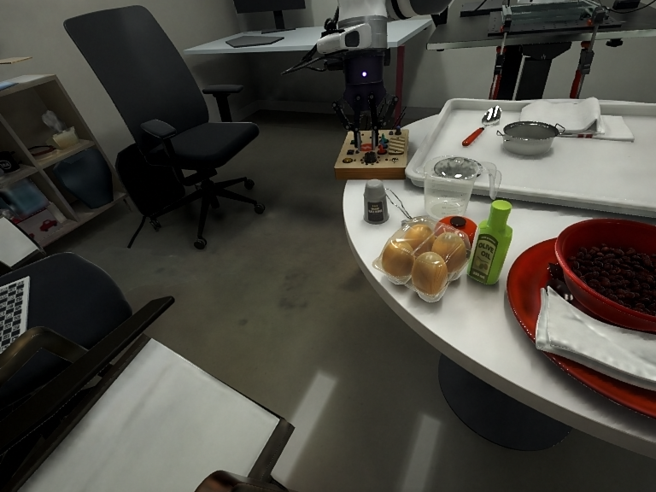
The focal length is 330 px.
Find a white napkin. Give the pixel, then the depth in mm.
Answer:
(610, 355), 309 mm

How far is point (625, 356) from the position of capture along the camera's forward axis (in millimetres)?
306

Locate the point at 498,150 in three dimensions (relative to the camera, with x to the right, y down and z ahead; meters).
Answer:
(0.367, -0.205, 0.701)

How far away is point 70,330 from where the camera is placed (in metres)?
0.761

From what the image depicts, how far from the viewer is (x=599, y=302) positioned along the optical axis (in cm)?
34.9

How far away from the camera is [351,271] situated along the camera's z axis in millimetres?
1517

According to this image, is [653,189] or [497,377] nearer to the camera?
[497,377]

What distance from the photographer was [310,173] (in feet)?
7.505

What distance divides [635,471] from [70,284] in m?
1.577

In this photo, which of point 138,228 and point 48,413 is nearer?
point 48,413

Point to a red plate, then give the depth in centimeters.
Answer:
[528, 290], 40.3 centimeters

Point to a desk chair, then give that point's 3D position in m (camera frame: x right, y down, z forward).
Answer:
[164, 91], at (-0.853, -0.804, 1.697)

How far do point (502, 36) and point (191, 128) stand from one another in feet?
5.284

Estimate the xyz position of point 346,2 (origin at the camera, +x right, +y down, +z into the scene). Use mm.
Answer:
(31, -410, 547)

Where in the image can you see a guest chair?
[224, 444]

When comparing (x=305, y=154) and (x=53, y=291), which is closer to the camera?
(x=53, y=291)

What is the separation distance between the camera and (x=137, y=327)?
70.9 centimetres

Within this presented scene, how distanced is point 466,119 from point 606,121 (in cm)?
29.7

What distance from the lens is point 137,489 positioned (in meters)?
0.618

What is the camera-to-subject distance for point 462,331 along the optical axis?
1.277 ft

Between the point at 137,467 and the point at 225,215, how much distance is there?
59.94 inches
